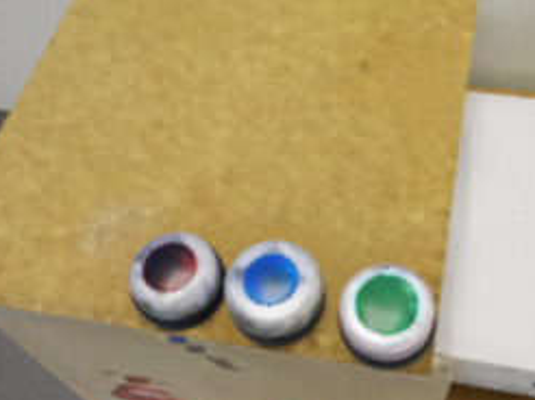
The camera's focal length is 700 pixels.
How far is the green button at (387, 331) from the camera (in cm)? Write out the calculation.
Physical size ≈ 7.3 cm
Endpoints: (387, 263), (387, 369)
Apparent size = 369 - 263 = 106 px
Distance from the camera = focal length * physical size / apparent size = 700 * 7.3 / 106 = 48.2 cm
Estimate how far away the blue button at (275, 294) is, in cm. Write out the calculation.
Physical size ≈ 7.6 cm
Endpoints: (251, 245), (299, 341)
Apparent size = sqrt((299 - 251)^2 + (341 - 245)^2) = 107 px
Distance from the camera = focal length * physical size / apparent size = 700 * 7.6 / 107 = 49.7 cm
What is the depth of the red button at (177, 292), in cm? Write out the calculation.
Physical size ≈ 7.1 cm
Endpoints: (177, 232), (177, 330)
Apparent size = 330 - 232 = 98 px
Distance from the camera = focal length * physical size / apparent size = 700 * 7.1 / 98 = 50.7 cm
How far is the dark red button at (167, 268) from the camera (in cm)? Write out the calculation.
Physical size ≈ 3.8 cm
Endpoints: (150, 286), (188, 248)
Apparent size = sqrt((188 - 150)^2 + (286 - 248)^2) = 54 px
Distance from the camera = focal length * physical size / apparent size = 700 * 3.8 / 54 = 49.3 cm
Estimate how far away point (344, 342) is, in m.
0.492
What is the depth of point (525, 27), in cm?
81.9
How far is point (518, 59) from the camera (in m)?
0.871
